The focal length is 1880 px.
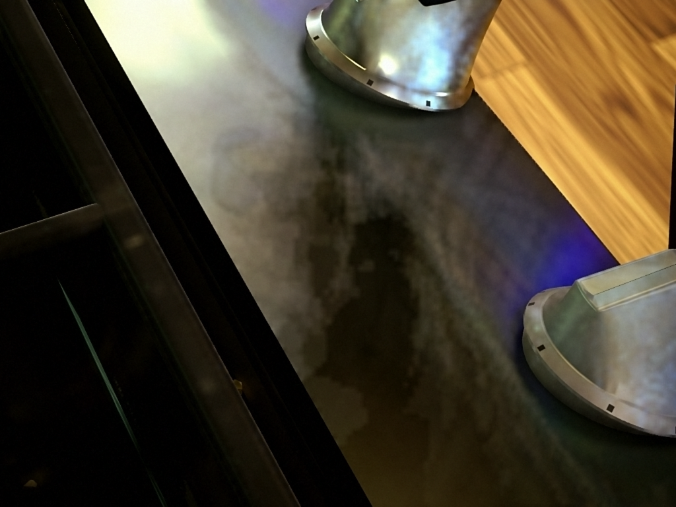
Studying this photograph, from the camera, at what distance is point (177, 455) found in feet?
1.455

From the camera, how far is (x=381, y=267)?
0.443 metres

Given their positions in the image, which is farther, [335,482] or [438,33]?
[438,33]

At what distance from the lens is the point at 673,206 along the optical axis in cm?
106.5

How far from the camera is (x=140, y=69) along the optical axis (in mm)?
491

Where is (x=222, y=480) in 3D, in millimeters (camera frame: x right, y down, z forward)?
(-26, 52, 426)

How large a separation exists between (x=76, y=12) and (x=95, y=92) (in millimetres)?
41

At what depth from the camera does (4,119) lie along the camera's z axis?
21.13 inches

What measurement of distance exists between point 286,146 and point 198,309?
53mm

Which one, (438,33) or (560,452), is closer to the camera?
(560,452)

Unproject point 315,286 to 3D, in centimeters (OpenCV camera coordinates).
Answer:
(-0.5, 0.8, 43.5)

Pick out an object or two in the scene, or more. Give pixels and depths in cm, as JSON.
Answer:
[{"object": "stovetop", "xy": [245, 445], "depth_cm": 39.5}]

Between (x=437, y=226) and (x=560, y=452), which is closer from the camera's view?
(x=560, y=452)

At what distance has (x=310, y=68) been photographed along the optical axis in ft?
1.649

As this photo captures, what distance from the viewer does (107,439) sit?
458 mm

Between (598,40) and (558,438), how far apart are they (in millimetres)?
1534

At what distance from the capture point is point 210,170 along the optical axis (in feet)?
1.519

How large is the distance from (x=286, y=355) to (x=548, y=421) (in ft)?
0.195
